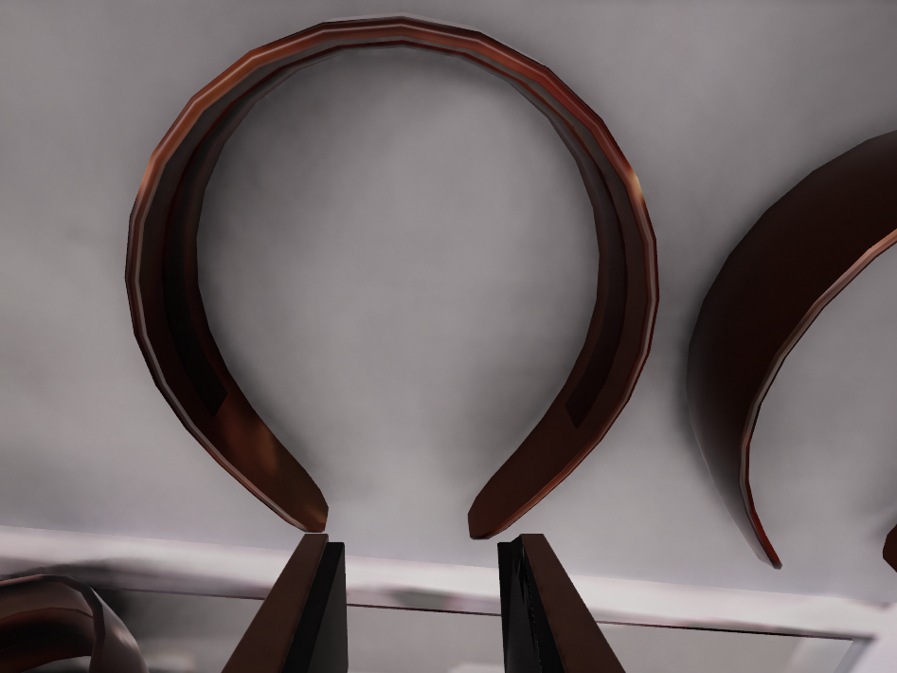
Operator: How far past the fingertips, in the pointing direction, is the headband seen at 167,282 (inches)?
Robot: 2.2 inches from the fingertips.
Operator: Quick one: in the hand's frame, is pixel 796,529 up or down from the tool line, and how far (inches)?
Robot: Move 1.7 inches down.
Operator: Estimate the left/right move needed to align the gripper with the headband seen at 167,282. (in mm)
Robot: Roughly 67 millimetres to the left.
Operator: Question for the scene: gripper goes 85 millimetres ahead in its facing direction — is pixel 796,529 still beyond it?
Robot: Yes
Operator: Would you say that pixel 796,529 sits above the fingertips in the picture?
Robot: Yes.
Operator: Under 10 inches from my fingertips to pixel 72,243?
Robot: Yes
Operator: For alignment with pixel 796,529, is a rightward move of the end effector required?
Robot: Yes
